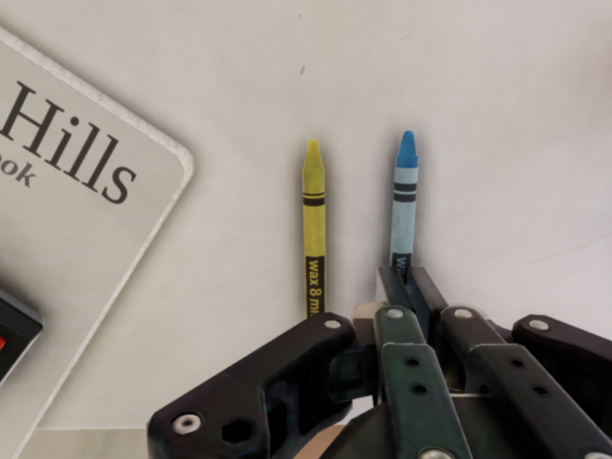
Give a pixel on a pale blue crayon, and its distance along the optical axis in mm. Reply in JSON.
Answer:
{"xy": [402, 255], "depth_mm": 162}

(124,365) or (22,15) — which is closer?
(22,15)

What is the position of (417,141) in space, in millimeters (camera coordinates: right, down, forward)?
(40, -32, 159)

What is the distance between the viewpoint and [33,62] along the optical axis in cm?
13.7

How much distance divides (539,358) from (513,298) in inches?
2.72

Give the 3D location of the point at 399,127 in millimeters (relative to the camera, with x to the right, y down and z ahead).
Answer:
(33, -37, 157)

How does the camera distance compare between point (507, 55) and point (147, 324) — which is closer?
point (507, 55)

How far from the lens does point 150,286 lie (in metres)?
0.178

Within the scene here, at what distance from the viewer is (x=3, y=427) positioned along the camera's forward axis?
181 mm

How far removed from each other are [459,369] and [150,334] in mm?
124

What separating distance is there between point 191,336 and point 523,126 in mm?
152

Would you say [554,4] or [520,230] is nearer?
[554,4]

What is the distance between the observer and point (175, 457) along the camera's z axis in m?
0.079

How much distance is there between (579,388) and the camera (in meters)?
0.116

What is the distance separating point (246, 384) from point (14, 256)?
0.113 meters

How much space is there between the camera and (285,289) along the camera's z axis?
0.178 metres

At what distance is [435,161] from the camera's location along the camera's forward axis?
161 millimetres

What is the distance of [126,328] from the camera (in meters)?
0.184

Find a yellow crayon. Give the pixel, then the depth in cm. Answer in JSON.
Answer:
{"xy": [314, 180], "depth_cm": 15.5}
